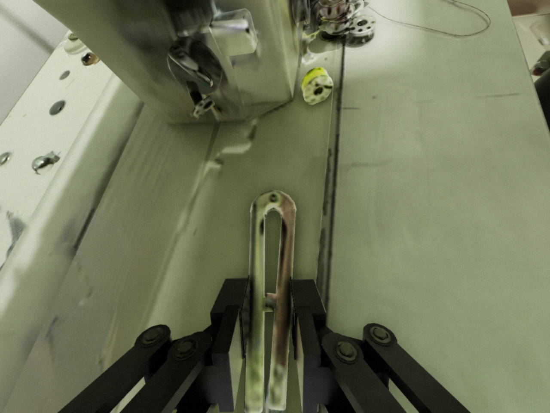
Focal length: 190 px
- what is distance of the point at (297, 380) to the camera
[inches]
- 3.5 in
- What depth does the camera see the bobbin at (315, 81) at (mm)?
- 125 mm
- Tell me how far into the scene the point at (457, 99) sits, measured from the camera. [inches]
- 4.6 in
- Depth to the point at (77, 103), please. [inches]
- 8.6 in
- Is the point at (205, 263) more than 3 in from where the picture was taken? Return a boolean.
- true
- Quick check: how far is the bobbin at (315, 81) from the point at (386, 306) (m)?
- 0.135 m
